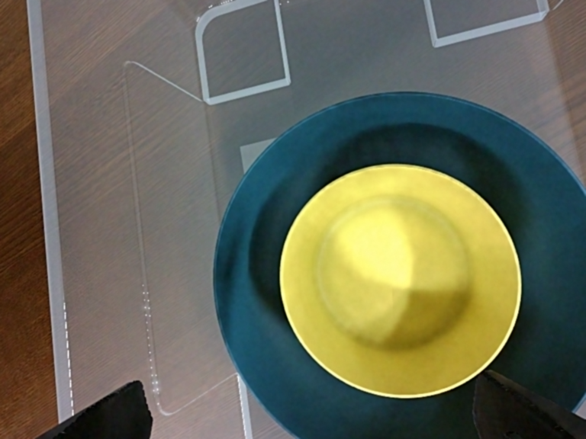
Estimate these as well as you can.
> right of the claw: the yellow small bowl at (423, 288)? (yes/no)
yes
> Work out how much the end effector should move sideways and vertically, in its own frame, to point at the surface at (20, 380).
left by 9.7 in, then down by 6.1 in
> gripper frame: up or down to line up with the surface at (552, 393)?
down
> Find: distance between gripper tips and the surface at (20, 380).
13.2 in
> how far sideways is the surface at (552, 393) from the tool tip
right by 4.9 in
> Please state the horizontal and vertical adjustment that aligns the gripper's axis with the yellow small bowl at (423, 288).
right by 2.9 in, then down by 1.4 in
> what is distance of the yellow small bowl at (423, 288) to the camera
8.6 in
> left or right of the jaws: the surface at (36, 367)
left
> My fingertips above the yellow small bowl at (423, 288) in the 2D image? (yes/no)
no
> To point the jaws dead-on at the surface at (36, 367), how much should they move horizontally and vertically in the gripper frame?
left by 9.0 in, then down by 5.6 in
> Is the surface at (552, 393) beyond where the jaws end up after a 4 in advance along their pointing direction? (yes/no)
no
